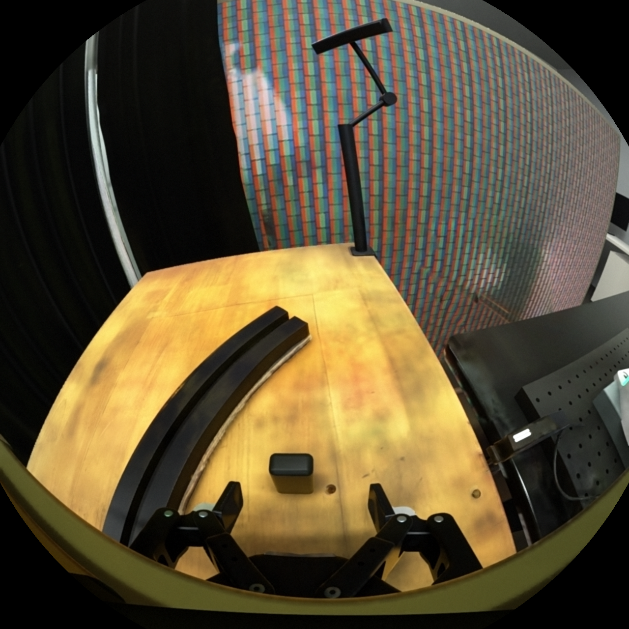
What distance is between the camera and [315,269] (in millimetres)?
481

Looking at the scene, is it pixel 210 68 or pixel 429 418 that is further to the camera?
pixel 210 68

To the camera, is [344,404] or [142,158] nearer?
[344,404]

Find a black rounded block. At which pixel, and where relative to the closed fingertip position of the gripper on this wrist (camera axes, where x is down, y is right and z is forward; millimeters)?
(292,470), offset (-26, -7, -15)

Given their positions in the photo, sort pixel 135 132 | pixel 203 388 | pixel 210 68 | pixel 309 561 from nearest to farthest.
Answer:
pixel 309 561, pixel 203 388, pixel 210 68, pixel 135 132

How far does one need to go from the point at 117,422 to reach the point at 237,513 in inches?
8.84

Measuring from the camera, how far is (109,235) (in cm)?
47.2

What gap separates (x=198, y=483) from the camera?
174 mm

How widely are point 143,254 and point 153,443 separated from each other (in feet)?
1.946

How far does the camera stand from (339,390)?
10.08 inches

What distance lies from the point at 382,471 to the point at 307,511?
7.3 centimetres

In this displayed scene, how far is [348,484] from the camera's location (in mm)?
174

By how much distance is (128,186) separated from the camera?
1.482 feet

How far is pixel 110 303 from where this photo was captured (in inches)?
20.33

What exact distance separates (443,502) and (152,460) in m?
0.261

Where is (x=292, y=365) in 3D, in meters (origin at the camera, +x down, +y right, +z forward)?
(0.061, -0.027, 0.289)

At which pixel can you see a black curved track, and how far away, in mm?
(160, 482), 146 mm

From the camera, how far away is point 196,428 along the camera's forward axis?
19.1 centimetres

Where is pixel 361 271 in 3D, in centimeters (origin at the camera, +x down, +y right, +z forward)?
(-8.4, 9.2, 46.4)
